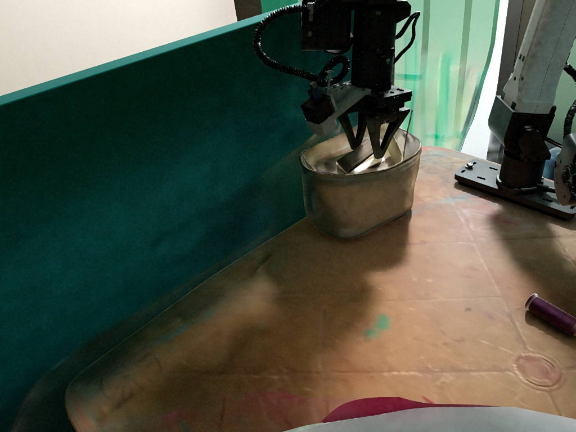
Taking 0.3 metres as the threshold, is pixel (562, 48) beyond it from the camera? Answer yes or no. Answer: Yes
What depth would a depth sensor at the camera report for the purple thread spool at pixel (544, 310), in meters? Answer: 0.559
Is pixel (547, 187) farther from the camera than pixel (336, 413)? Answer yes or no. Answer: Yes
